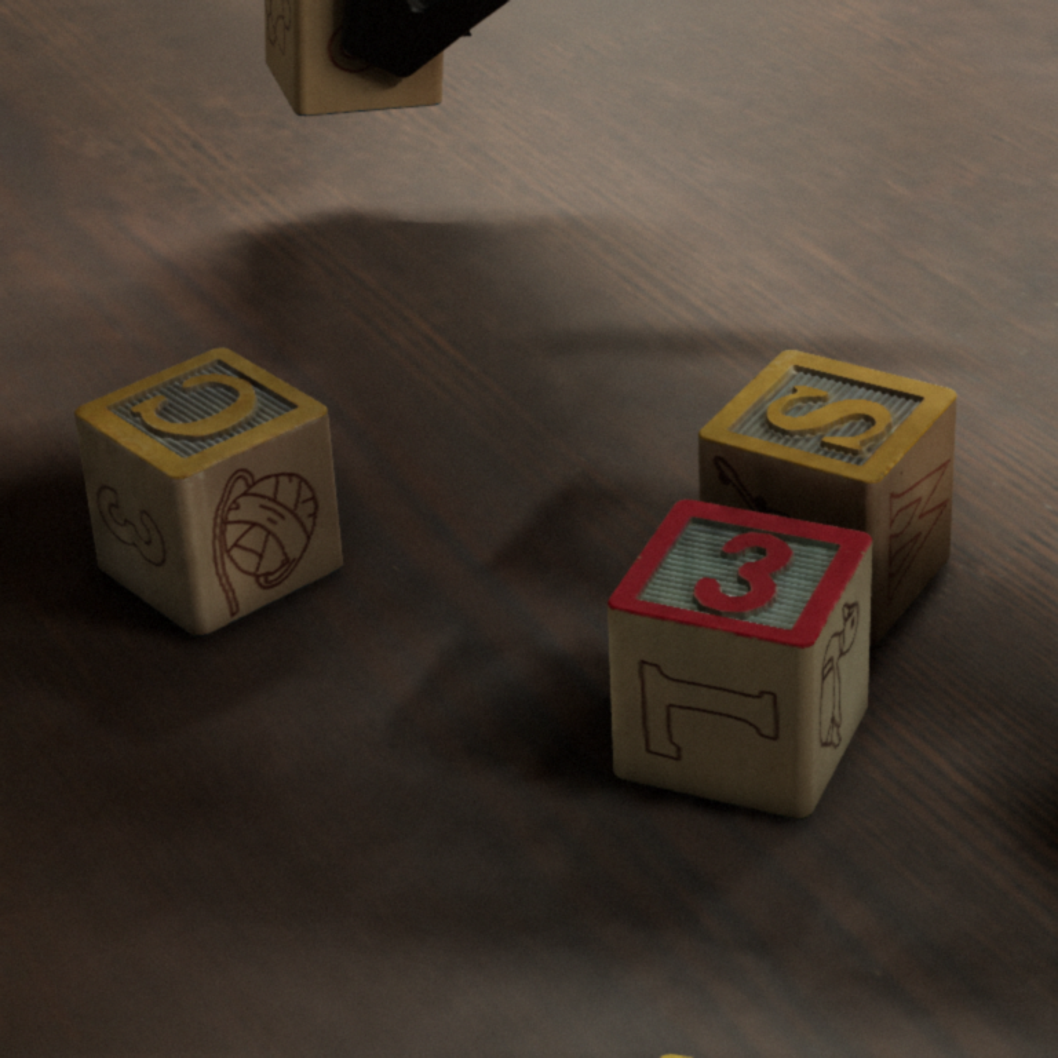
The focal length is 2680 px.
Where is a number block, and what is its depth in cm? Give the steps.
Position in the image: (747, 633)
Edge pixels: (710, 798), (763, 513)
Size in the image = √((763 − 710)² + (798 − 513)²) = 290 px
Physical size ≈ 4.1 cm
Depth = focal length × physical size ÷ size in the image = 2680 × 4.1 ÷ 290 = 37.9 cm
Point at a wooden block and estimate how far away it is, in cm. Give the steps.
Position in the image: (252, 478)
Edge pixels: (192, 358), (234, 621)
Size in the image = √((234 − 192)² + (621 − 358)²) = 266 px
Physical size ≈ 4.4 cm
Depth = focal length × physical size ÷ size in the image = 2680 × 4.4 ÷ 266 = 44.3 cm
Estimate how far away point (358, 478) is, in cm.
45.6
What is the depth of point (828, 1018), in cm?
34.1
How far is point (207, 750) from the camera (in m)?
0.395
